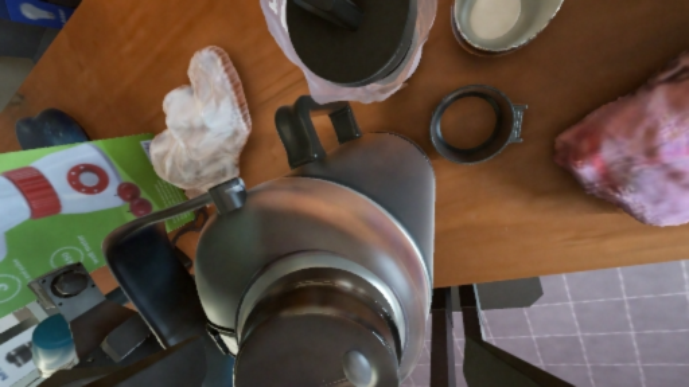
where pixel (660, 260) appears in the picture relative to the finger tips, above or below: above
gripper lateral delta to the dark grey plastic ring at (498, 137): right 0.16 meters
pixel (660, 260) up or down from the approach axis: down
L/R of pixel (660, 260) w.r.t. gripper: right
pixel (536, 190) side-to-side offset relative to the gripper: right 0.21 meters
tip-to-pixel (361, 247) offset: right 0.01 meters / up 0.03 meters / forward 0.02 meters
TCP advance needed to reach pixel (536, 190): 0.20 meters
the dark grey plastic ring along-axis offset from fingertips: 0.19 meters
